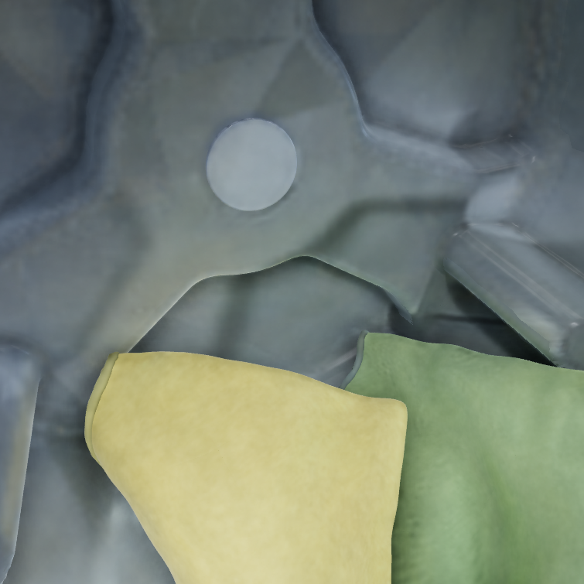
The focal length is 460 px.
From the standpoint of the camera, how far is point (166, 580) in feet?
0.45

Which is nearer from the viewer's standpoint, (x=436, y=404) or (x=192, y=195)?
(x=192, y=195)

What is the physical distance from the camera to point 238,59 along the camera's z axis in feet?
0.38

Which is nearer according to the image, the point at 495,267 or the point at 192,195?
the point at 192,195

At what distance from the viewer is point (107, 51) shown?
0.12 metres

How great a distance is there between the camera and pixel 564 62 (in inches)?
5.93

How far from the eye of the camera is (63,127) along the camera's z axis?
0.12 meters

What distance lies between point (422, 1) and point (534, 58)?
4.9cm

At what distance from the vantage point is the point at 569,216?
15.8cm

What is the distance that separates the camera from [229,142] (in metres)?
0.12

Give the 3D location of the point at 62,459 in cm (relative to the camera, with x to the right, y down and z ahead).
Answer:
(-7.5, 5.6, 15.2)

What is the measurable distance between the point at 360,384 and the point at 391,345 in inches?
0.82

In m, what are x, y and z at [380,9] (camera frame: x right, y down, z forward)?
(0.025, -0.079, 0.134)

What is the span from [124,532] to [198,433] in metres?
0.04

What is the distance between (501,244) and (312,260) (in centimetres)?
6.9

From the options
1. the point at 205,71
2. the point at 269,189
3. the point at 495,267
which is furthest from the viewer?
the point at 495,267

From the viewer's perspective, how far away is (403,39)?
141 millimetres
